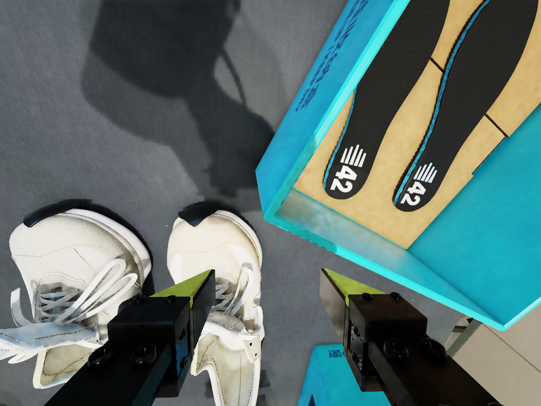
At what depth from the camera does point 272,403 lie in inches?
18.51

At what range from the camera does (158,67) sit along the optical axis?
20.1 cm

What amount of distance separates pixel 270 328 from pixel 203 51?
443 mm

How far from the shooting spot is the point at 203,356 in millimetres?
259

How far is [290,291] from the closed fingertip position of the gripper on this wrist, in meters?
0.252

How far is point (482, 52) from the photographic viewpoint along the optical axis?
0.709 ft

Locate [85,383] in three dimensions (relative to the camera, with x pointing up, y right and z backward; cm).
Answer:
(-4.5, -4.6, -4.8)

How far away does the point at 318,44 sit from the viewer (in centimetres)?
20.9

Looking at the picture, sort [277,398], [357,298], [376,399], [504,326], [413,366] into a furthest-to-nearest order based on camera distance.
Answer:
1. [277,398]
2. [376,399]
3. [504,326]
4. [357,298]
5. [413,366]

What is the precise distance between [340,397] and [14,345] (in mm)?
427

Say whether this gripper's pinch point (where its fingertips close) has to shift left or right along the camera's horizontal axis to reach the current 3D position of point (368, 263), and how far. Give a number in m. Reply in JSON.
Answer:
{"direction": "right", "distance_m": 0.078}

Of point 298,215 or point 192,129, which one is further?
point 192,129

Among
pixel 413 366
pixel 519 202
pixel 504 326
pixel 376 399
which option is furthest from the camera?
pixel 376 399

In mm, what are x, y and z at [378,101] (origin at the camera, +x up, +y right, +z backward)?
(120, 127, -224)

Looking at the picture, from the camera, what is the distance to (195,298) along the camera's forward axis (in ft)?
0.262

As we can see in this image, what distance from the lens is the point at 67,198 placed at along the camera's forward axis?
0.785ft

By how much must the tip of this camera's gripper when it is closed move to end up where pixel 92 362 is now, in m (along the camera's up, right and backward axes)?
(0.007, -0.045, 0.064)

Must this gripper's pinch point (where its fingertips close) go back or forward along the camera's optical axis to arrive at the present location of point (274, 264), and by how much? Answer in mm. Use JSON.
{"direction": "forward", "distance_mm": 198}

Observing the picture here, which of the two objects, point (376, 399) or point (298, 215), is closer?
point (298, 215)

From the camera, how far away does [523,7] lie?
200 mm

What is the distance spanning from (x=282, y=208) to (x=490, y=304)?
10.76 inches

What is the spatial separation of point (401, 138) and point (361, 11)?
169 millimetres

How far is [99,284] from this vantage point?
217mm

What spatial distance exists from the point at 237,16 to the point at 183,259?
26.8 centimetres

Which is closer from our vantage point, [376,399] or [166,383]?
[166,383]

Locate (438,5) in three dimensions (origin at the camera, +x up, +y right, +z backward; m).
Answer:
(0.201, 0.170, -0.193)

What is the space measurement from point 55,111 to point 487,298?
52.6cm
